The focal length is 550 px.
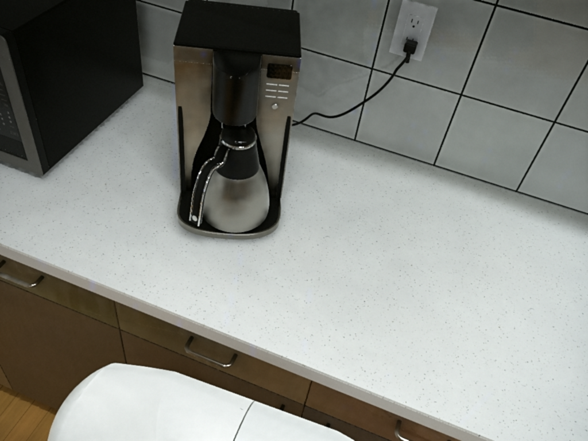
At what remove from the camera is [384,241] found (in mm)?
1148

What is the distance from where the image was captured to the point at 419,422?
0.92m

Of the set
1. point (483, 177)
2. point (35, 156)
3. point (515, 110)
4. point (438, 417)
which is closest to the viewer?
point (438, 417)

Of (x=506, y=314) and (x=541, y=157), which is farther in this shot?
(x=541, y=157)

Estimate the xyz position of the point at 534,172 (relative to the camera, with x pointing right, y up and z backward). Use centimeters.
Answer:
(54.8, 10.9, -125.7)

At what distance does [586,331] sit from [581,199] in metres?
0.35

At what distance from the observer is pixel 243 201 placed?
1040mm

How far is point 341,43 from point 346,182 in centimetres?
30.6

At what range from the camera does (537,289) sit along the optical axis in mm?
1105

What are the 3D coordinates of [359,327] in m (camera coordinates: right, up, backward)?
(0.118, -0.192, -0.992)

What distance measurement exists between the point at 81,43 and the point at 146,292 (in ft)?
1.74

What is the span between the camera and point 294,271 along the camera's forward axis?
1.06m

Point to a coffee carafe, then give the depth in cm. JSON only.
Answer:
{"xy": [227, 194], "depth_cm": 103.0}

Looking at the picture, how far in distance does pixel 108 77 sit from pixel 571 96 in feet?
3.25

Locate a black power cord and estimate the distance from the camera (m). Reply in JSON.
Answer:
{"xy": [412, 47], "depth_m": 1.129}

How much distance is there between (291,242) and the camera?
43.95 inches

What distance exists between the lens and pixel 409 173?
1.31 m

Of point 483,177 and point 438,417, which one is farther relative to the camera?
point 483,177

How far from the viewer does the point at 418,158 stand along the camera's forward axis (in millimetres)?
1340
